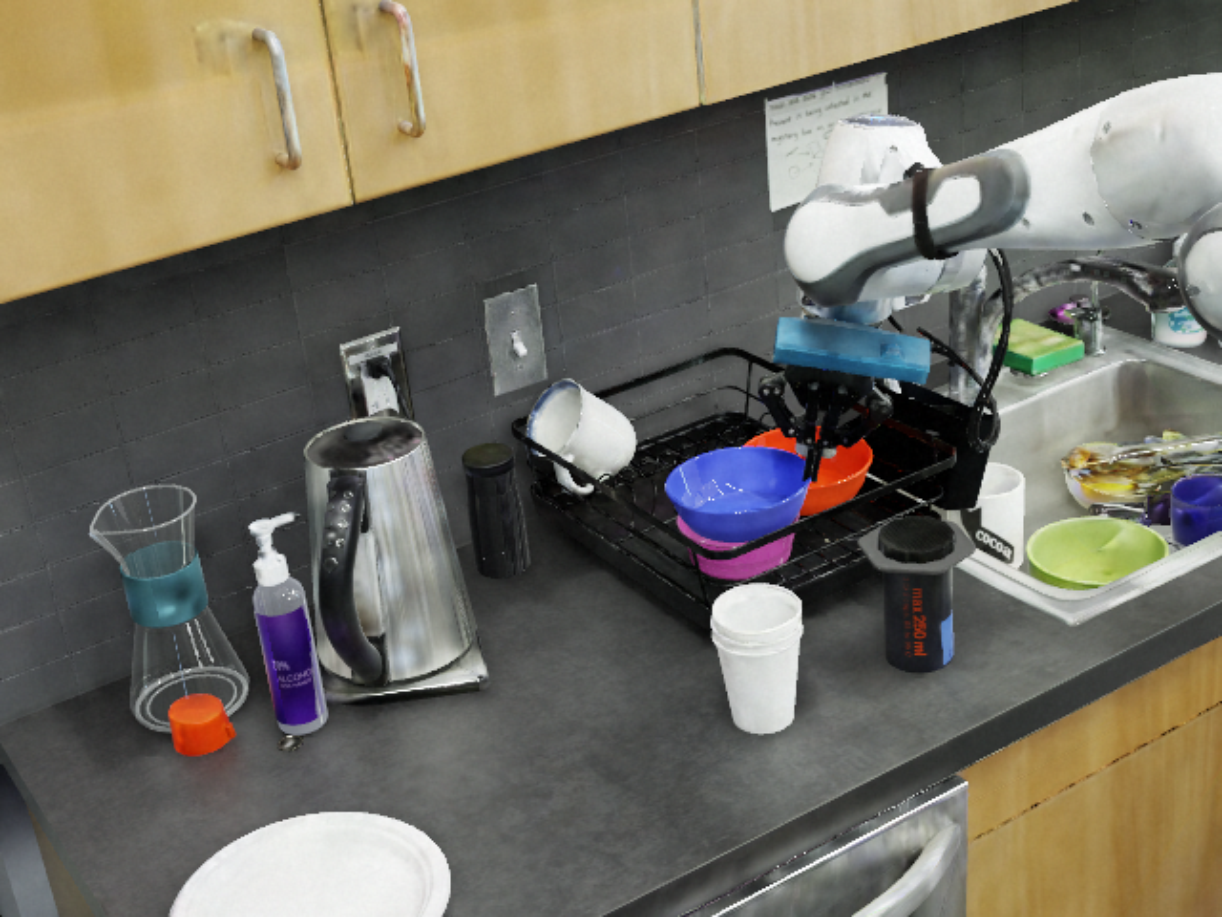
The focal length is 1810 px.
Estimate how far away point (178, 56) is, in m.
1.322
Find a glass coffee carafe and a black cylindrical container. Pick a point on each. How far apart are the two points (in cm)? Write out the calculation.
Glass coffee carafe: pixel (146, 518), depth ≈ 169.5 cm
Black cylindrical container: pixel (497, 495), depth ≈ 185.6 cm
Difference across the image ≈ 32.0 cm
Depth difference = 185.6 − 169.5 = 16.1 cm
Straight-line distance = √(difference across the image² + depth difference²) = √(32.0² + 16.1²) = 35.8 cm
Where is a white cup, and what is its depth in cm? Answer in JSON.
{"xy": [770, 682], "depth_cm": 157.3}
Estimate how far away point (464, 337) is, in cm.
188.8
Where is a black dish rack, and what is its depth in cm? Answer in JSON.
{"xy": [625, 501], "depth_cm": 176.1}
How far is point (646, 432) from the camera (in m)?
2.065
